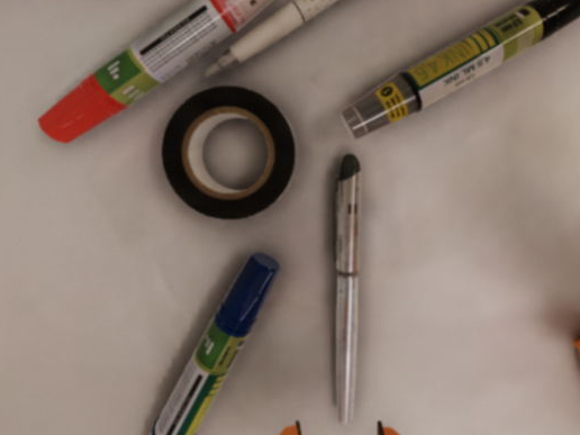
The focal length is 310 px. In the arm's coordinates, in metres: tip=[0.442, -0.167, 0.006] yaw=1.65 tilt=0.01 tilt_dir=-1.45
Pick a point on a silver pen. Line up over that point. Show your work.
Silver pen: at (347, 337)
Going straight down, the gripper lands at: (342, 379)
Gap right in the picture ≈ 0.003 m
Gap up in the picture ≈ 0.022 m
Picture right, in the arm's axes = (cos(yaw), sin(yaw)) = (cos(1.65), sin(1.65)) = (-0.079, 0.997)
Picture up, in the arm's axes = (-sin(yaw), cos(yaw)) = (-0.997, -0.079)
Move = gap right × picture right + gap up × picture up = 0.003 × (-0.079, 0.997) + 0.022 × (-0.997, -0.079) = (-0.022, 0.001) m
New position = tip + move = (0.442, -0.167) + (-0.022, 0.001) = (0.420, -0.166) m
Distance to move = √((-0.022)² + 0.001²) = 0.022 m
Already lined up (within 0.02 m)? 0.022 ≥ 0.02, so no
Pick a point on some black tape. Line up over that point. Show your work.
Black tape: at (201, 187)
Going straight down, the gripper lands at: (342, 379)
Gap right in the picture ≈ -0.066 m
Gap up in the picture ≈ 0.095 m
Picture right, in the arm's axes = (cos(yaw), sin(yaw)) = (cos(1.65), sin(1.65)) = (-0.079, 0.997)
Picture up, in the arm's axes = (-sin(yaw), cos(yaw)) = (-0.997, -0.079)
Move = gap right × picture right + gap up × picture up = -0.066 × (-0.079, 0.997) + 0.095 × (-0.997, -0.079) = (-0.090, -0.073) m
New position = tip + move = (0.442, -0.167) + (-0.090, -0.073) = (0.352, -0.240) m
Distance to move = √((-0.090)² + (-0.073)²) = 0.116 m
Already lined up (within 0.02 m)? 0.116 ≥ 0.02, so no
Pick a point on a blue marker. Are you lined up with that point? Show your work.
Blue marker: at (164, 432)
Going straight down, the gripper lands at: (342, 379)
Gap right in the picture ≈ -0.084 m
Gap up in the picture ≈ -0.019 m
Picture right, in the arm's axes = (cos(yaw), sin(yaw)) = (cos(1.65), sin(1.65)) = (-0.079, 0.997)
Picture up, in the arm's axes = (-sin(yaw), cos(yaw)) = (-0.997, -0.079)
Move = gap right × picture right + gap up × picture up = -0.084 × (-0.079, 0.997) + (-0.019) × (-0.997, -0.079) = (0.026, -0.082) m
New position = tip + move = (0.442, -0.167) + (0.026, -0.082) = (0.468, -0.249) m
Distance to move = √(0.026² + (-0.082)²) = 0.086 m
Lined up (within 0.02 m)? 0.086 ≥ 0.02, so no
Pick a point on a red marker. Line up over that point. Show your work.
Red marker: at (164, 42)
Going straight down, the gripper lands at: (342, 379)
Gap right in the picture ≈ -0.080 m
Gap up in the picture ≈ 0.160 m
Picture right, in the arm's axes = (cos(yaw), sin(yaw)) = (cos(1.65), sin(1.65)) = (-0.079, 0.997)
Picture up, in the arm's axes = (-sin(yaw), cos(yaw)) = (-0.997, -0.079)
Move = gap right × picture right + gap up × picture up = -0.080 × (-0.079, 0.997) + 0.160 × (-0.997, -0.079) = (-0.153, -0.092) m
New position = tip + move = (0.442, -0.167) + (-0.153, -0.092) = (0.289, -0.259) m
Distance to move = √((-0.153)² + (-0.092)²) = 0.179 m
Already lined up (within 0.02 m)? 0.179 ≥ 0.02, so no
